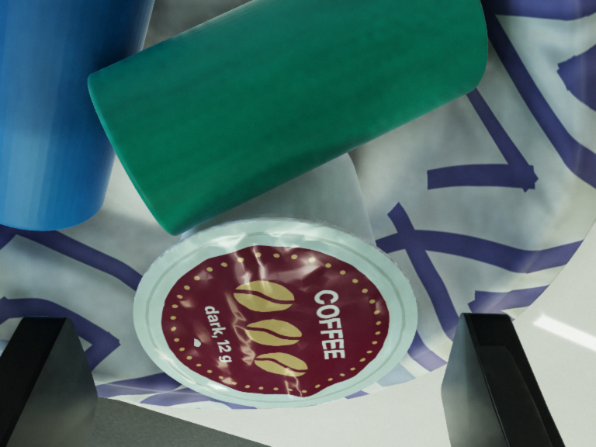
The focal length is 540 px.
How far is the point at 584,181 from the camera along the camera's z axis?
3.53 inches

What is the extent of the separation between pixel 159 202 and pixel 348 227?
3.2 centimetres

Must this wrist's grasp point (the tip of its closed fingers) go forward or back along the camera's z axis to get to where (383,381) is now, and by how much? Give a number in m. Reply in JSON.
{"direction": "forward", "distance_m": 0.029}

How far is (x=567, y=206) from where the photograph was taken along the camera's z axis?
0.093 m

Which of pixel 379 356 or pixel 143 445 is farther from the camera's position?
pixel 143 445

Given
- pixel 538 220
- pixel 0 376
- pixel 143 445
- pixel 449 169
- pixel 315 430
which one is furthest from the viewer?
pixel 143 445

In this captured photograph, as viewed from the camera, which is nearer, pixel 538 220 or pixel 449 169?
pixel 538 220

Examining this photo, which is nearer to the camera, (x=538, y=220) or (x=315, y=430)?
(x=538, y=220)

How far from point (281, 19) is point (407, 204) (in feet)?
0.205

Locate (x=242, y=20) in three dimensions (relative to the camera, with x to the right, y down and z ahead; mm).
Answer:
(-8, -30, 81)

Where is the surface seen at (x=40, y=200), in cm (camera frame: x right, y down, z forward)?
(-4.9, -0.4, 10.4)

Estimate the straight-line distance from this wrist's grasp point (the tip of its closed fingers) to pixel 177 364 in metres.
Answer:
0.021

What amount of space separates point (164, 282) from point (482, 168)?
6.5 cm

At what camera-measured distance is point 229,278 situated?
0.089 m

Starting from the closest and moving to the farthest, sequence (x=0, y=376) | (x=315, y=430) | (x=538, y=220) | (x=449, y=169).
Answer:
(x=0, y=376) → (x=538, y=220) → (x=449, y=169) → (x=315, y=430)

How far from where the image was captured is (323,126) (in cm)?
8.3

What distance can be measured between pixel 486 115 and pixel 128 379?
99mm

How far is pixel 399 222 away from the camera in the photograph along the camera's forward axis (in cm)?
13.1

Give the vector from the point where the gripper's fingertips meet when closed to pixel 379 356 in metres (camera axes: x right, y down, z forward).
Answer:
(0.020, 0.006, 0.006)

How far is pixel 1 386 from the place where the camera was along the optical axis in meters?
0.074

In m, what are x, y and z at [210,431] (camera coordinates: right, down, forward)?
(-0.276, 0.657, 1.717)

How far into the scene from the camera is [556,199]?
9.3 centimetres

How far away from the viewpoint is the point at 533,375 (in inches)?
2.98

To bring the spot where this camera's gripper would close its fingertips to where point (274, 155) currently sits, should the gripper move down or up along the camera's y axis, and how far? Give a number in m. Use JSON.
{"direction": "up", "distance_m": 0.030}

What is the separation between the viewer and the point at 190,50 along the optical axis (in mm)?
80

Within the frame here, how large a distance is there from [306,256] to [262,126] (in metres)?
0.021

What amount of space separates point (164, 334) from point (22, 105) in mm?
46
